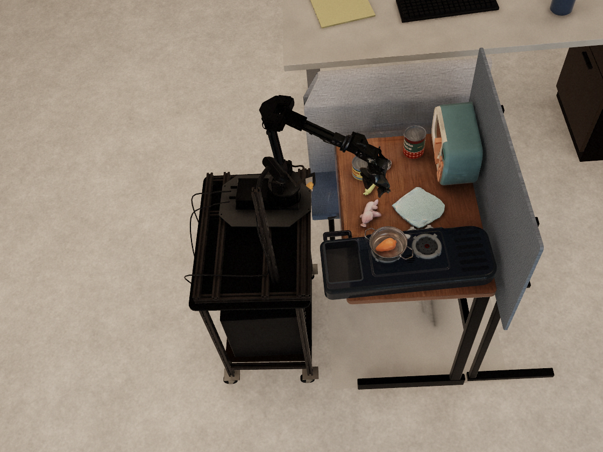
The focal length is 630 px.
How much farther into the scene does the black computer keyboard at pixel 469,4 lie than the silver pot at pixel 385,234? Give it in m.
0.62

How much farther into the scene does the point at 328,61 lie than the tomato sauce can at pixel 412,134? Give it in m.
0.35

What is the distance between the camera and the light blue cloth at pixel 426,209? Give it in m.
1.86

Depth to the point at 281,214, please. Give it in m.
1.93

Which is the closer of the two, the point at 307,13 or the dark blue toy stove at pixel 462,263?
dark blue toy stove at pixel 462,263

Camera-wise, the point at 598,138 or the point at 343,275, which is closer?
point at 343,275

